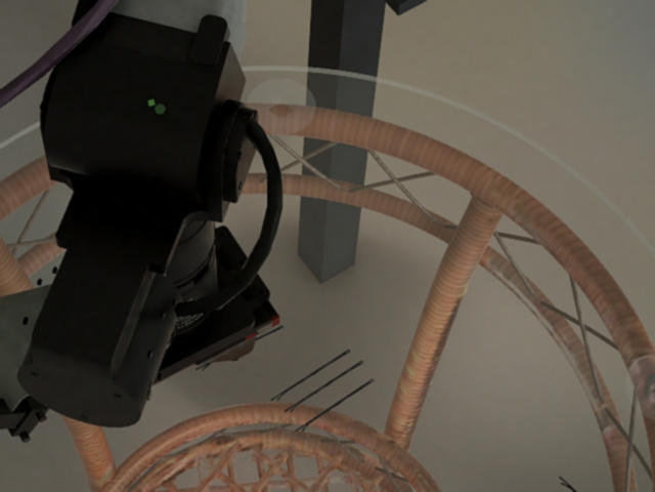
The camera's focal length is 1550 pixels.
The distance between the lens and the spot at pixel (x=417, y=1) is 1.076 meters.
The camera sees the spot at pixel (x=82, y=368) at a depth of 0.646 meters.
The camera is separated from the spot at pixel (x=198, y=311) by 0.670 meters.
